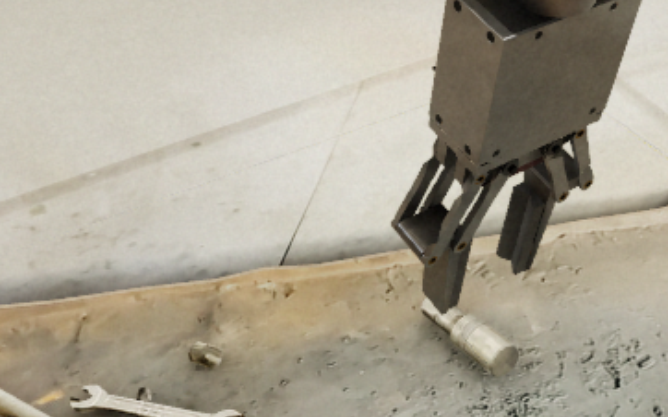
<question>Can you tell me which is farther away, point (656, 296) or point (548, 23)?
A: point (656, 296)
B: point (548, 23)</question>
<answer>A</answer>
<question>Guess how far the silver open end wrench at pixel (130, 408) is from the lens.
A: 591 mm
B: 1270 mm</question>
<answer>A</answer>
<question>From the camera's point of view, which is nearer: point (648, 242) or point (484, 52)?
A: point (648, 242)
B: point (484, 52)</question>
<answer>B</answer>
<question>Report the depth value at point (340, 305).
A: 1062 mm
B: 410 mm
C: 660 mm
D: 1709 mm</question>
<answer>C</answer>
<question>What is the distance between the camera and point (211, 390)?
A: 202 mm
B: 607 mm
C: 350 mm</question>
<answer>B</answer>
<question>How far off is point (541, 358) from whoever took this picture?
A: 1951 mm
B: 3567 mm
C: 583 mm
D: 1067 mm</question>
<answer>C</answer>
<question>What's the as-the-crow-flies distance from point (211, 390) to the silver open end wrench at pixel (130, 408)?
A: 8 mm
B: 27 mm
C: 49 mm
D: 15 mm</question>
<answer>C</answer>
